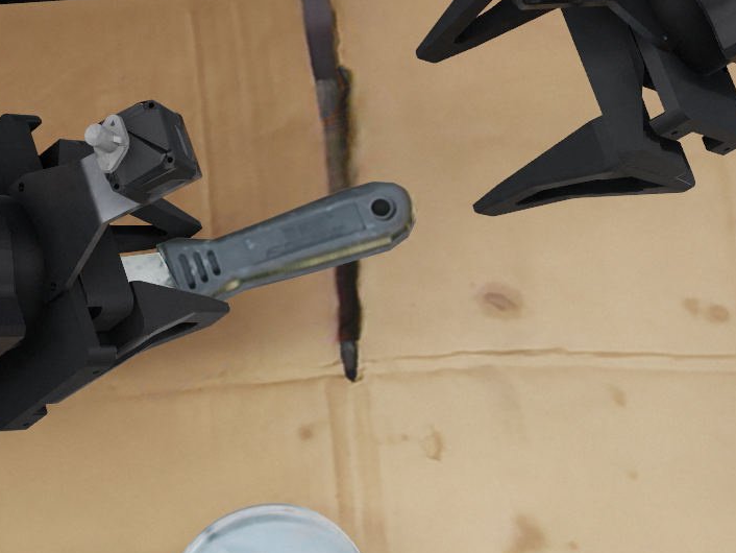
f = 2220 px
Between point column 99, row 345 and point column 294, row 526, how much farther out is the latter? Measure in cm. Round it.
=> 13
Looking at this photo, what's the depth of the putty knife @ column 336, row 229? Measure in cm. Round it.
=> 89
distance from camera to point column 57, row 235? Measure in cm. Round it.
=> 78
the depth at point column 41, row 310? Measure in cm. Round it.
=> 79
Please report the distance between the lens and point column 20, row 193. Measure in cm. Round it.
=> 80
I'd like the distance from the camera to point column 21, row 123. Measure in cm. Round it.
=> 81
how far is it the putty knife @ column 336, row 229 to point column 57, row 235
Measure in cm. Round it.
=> 14
